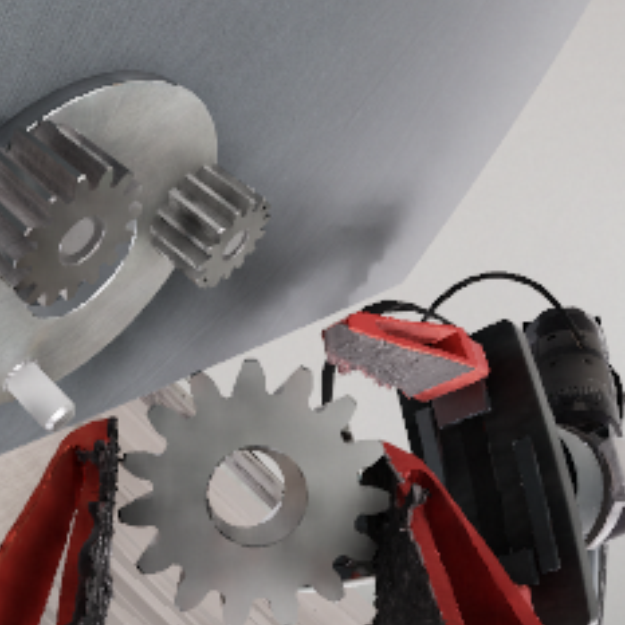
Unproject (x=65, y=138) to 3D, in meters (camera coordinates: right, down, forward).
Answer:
(-0.058, -0.043, 0.133)

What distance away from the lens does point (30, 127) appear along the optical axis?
134 millimetres

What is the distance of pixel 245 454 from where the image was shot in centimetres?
122.0

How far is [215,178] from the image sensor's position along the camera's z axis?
21.8 cm

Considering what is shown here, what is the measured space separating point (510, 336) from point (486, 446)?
1.49 inches

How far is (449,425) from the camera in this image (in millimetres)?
205

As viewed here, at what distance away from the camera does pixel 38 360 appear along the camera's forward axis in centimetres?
21.2

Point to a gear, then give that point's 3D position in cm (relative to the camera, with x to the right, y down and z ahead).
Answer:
(309, 468), at (0.0, 2.3, 9.0)

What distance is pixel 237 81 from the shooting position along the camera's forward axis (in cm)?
21.8

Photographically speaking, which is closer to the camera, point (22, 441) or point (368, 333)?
point (368, 333)

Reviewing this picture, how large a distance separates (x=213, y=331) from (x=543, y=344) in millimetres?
254

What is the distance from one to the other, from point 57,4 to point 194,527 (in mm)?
123

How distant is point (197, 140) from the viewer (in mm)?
207

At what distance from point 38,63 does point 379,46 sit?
223mm

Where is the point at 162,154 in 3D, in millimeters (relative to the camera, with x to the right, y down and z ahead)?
(-49, -54, 194)

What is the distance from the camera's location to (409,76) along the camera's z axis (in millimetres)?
384
